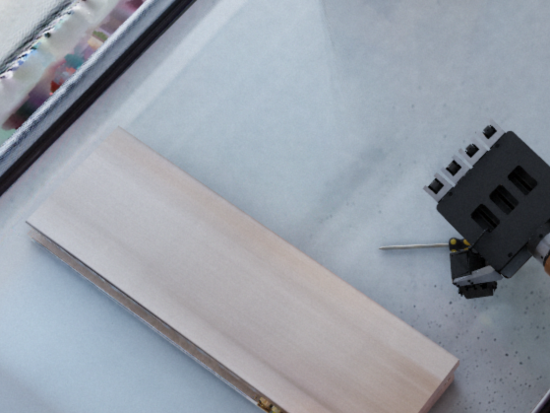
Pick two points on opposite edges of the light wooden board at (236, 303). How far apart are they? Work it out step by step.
True span ≈ 18.0 cm
Edges: (195, 360), (284, 239)
Apparent span = √((284 − 195)² + (360 − 239)²) = 150 px
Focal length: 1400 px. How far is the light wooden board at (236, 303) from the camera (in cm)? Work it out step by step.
Distance from the camera = focal length × true span / apparent span = 1400 × 18.0 / 150 = 168.0 cm
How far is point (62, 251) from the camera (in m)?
1.752
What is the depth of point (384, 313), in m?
1.656
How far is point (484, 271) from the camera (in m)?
1.555
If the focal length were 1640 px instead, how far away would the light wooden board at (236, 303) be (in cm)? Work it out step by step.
Distance from the camera = focal length × true span / apparent span = 1640 × 18.0 / 150 = 196.8 cm
